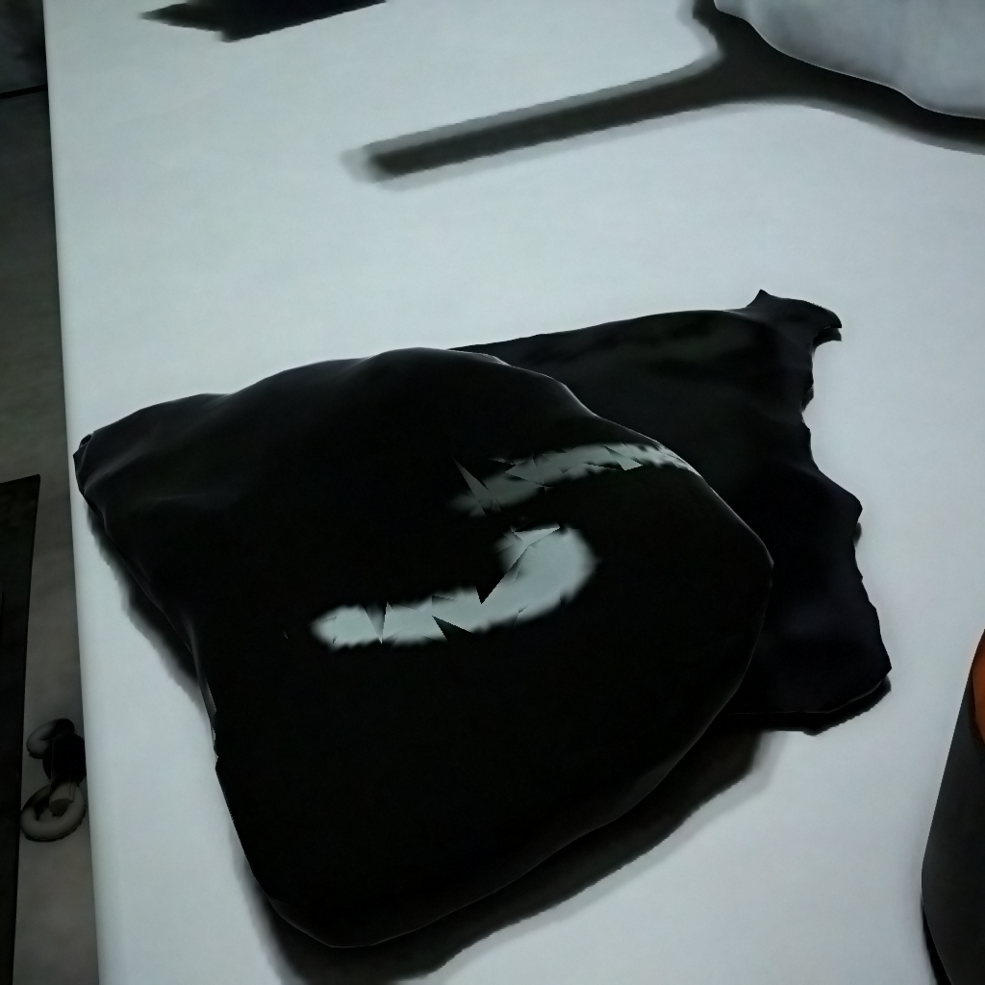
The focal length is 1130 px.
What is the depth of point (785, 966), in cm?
14.0
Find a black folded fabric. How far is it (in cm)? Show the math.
Location: (392, 671)
Edges: (204, 702), (702, 477)
Span in pixels = sqrt((702 - 204)**2 + (702 - 477)**2) = 546 px
Physical span ~ 7.5 cm
Depth = focal length * physical span / span in pixels = 1130 * 7.5 / 546 = 15.5 cm
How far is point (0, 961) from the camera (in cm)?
108.8
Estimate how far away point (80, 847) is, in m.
1.19
